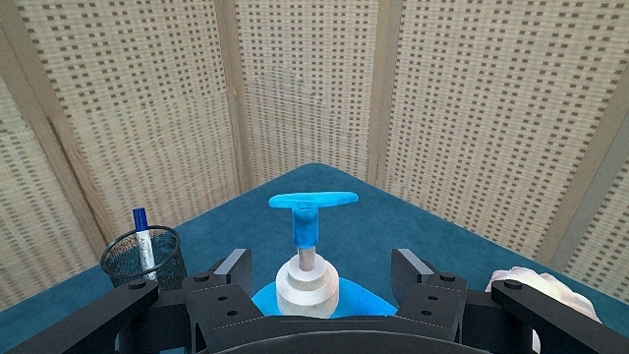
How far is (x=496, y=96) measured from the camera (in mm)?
792

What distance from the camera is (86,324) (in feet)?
0.255

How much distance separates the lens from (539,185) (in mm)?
807

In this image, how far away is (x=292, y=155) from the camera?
115.8 cm

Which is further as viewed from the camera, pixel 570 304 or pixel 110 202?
pixel 110 202

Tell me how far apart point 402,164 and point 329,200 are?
3.099 feet

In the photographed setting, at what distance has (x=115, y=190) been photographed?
0.833 meters

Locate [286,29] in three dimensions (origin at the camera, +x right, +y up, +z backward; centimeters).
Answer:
(-8.2, 43.3, -94.3)

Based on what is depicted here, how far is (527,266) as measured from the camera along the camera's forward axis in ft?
1.654

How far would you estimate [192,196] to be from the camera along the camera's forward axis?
3.428 feet

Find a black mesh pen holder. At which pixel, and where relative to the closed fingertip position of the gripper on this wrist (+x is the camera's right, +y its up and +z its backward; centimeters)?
[115,275], offset (-22.8, -6.8, -21.2)

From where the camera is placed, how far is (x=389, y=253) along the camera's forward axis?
0.531m

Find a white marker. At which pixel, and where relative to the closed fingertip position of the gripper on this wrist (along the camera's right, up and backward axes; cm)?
(148,258), offset (-22.0, -6.2, -26.9)

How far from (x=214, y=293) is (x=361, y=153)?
104.8 cm

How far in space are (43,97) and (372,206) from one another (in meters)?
0.701

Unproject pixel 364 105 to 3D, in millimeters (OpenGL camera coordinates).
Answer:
(157, 226, -1022)

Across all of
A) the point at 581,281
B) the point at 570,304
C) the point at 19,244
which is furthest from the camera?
the point at 581,281

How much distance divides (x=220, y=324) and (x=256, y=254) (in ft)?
1.567

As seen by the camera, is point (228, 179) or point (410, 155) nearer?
point (410, 155)
